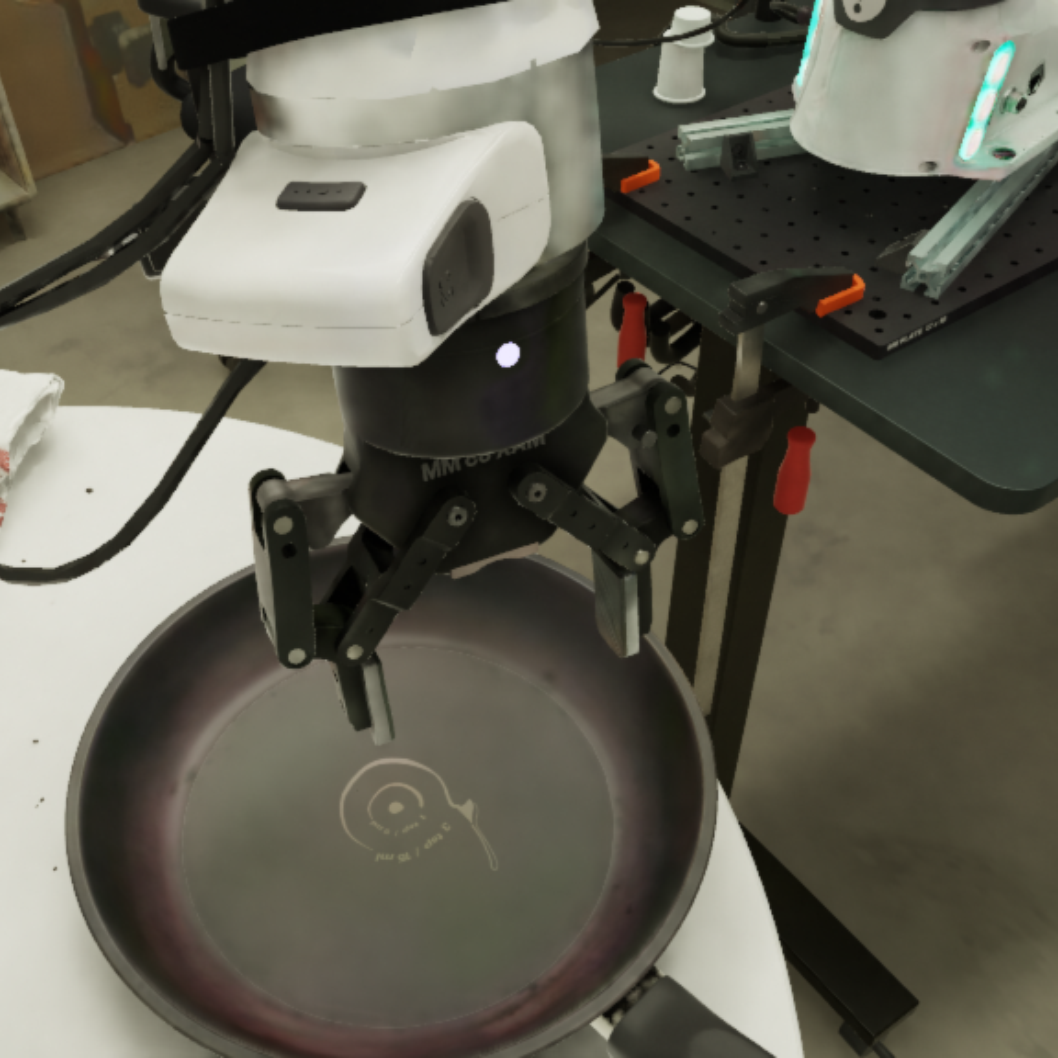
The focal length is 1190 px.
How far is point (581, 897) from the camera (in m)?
0.57
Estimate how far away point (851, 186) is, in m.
0.88
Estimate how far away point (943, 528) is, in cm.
175.9
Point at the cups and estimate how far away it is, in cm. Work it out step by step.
Pixel: (676, 78)
Edge pixels: (679, 47), (679, 102)
Size in pixels = 102 − 47 = 55 px
Physical size ≈ 4.4 cm
Distance = focal length × physical size / size in pixels = 1190 × 4.4 / 55 = 95.2 cm
